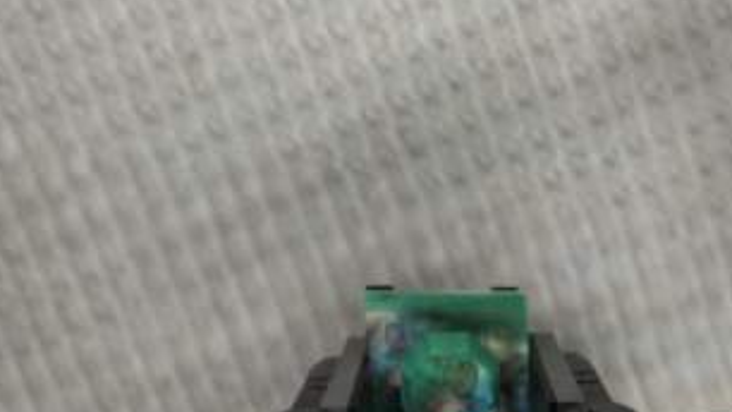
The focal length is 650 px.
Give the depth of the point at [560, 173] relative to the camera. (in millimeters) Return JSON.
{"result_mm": 169}
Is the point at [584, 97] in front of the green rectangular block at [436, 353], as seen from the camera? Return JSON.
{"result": false}
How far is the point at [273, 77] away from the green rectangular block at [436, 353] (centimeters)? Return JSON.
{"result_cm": 8.8}
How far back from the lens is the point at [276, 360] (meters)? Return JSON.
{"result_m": 0.185}
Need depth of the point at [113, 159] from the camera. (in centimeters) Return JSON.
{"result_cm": 18.3}
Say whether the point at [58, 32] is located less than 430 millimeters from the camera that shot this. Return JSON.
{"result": true}
